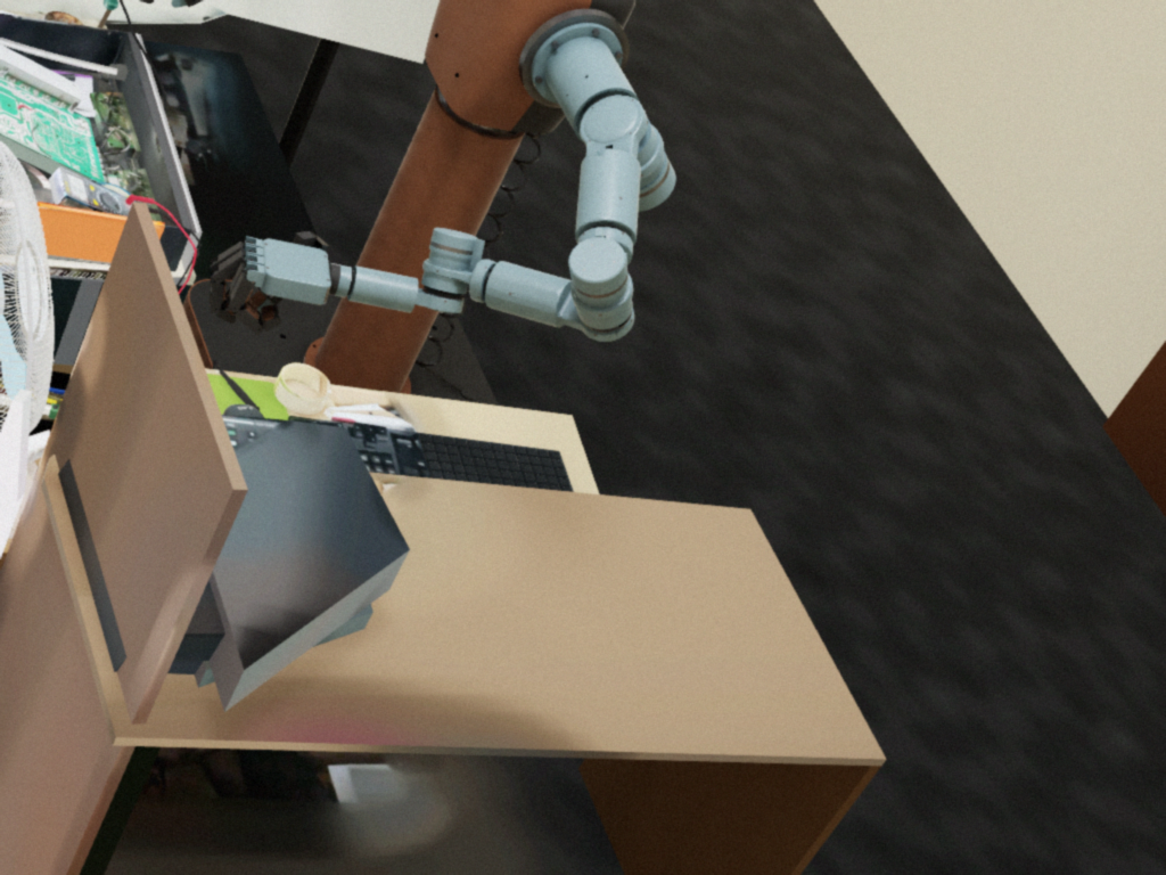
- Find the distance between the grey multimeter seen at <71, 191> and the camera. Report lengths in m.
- About 3.24 m.
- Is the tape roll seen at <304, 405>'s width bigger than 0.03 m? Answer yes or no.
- Yes
